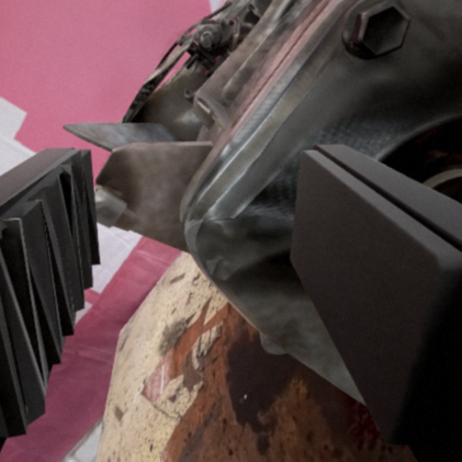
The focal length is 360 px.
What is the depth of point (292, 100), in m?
0.11
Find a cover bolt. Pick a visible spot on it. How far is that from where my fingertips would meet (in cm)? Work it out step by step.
Where the fingertips would meet: at (194, 208), depth ≈ 8.3 cm
Cover bolt: at (384, 26), depth ≈ 8.7 cm
Forward = object depth − fingertip depth = 8.7 − 8.3 = 0.4 cm
Right of the fingertips ≈ 4.6 cm
Down from the fingertips ≈ -4.4 cm
Straight-line distance = √(forward² + right² + down²) = √(0.4² + 4.6² + (-4.4)²) = 6.4 cm
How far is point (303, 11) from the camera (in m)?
0.14
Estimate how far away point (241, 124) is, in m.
0.12
